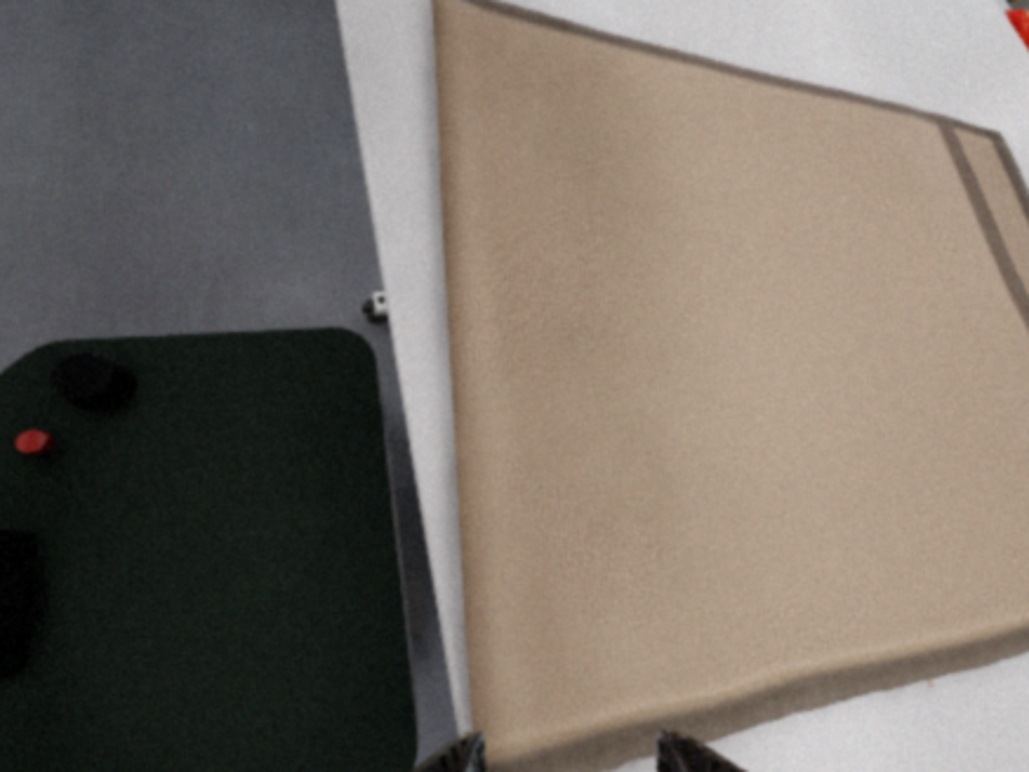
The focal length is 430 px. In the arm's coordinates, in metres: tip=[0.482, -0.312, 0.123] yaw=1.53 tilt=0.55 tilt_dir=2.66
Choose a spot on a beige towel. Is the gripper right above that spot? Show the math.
Beige towel: at (811, 344)
Going straight down, the gripper lands at: (520, 680)
Offset right in the image ≈ 0.145 m
Offset up in the image ≈ 0.134 m
Image right, in the arm's axes = (cos(yaw), sin(yaw)) = (cos(1.53), sin(1.53)) = (0.041, 0.999)
Image up, in the arm's axes = (-sin(yaw), cos(yaw)) = (-0.999, 0.041)
Move = offset right * image right + offset up * image up = 0.145 * (0.041, 0.999) + 0.134 * (-0.999, 0.041) = (-0.128, 0.150) m
Goal = tip + move = (0.482, -0.312) + (-0.128, 0.150) = (0.354, -0.162) m
Distance to move = sqrt((-0.128)^2 + 0.150^2) = 0.197 m
Lined up (within 0.02 m)? 0.197 >= 0.02, so no
